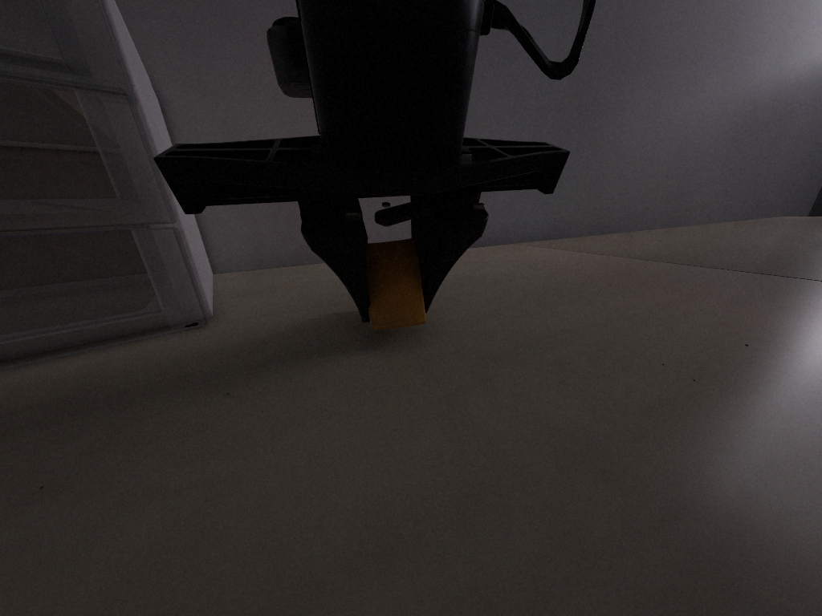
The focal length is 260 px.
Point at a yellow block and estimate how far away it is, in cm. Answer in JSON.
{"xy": [401, 275], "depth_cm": 14.8}
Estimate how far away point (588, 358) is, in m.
0.130
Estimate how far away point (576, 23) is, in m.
0.471
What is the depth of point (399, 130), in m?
0.080
